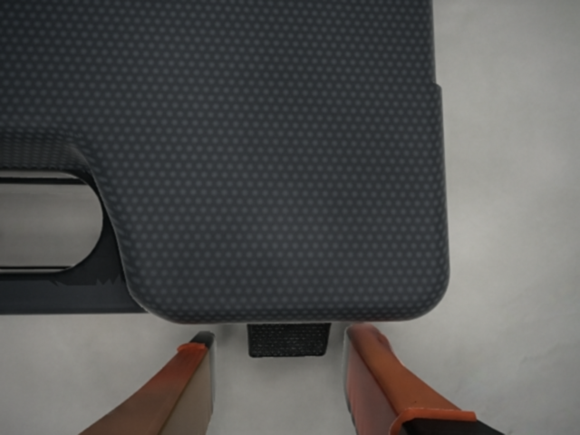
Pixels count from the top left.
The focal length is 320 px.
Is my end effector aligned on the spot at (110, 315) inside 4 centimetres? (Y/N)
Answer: N
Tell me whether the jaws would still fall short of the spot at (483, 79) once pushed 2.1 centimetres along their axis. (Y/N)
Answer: Y
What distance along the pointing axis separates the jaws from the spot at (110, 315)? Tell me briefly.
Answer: Around 1.6 centimetres to go.
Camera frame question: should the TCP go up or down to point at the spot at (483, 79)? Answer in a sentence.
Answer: It has to go up to point at the spot at (483, 79).
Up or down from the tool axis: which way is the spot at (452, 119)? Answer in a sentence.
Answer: For pointing at the spot at (452, 119), the required vertical shift in the gripper frame is up.
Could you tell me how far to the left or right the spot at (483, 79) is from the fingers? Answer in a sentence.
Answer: My estimate is 9.0 centimetres right.
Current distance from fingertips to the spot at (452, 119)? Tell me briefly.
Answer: My estimate: 12.0 centimetres.
